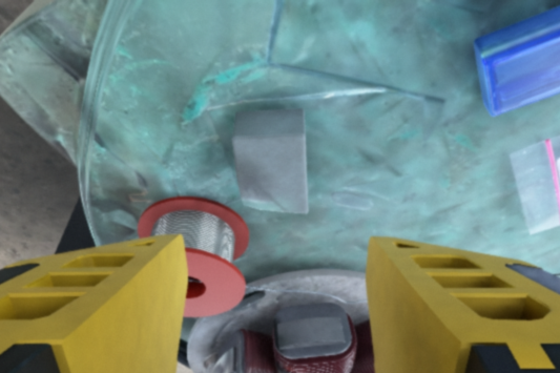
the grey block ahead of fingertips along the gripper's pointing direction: 0.037 metres
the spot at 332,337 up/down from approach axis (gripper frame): down by 0.077 metres
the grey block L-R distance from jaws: right by 0.001 metres
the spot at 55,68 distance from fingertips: 0.107 metres
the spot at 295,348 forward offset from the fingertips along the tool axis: 0.051 metres
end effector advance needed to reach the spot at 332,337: 0.053 metres
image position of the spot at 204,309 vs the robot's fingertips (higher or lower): lower
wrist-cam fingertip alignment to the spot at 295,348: right by 0.006 metres, then down by 0.081 metres
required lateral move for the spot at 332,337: right
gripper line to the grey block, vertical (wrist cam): up by 0.013 metres
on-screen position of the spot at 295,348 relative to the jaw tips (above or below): below
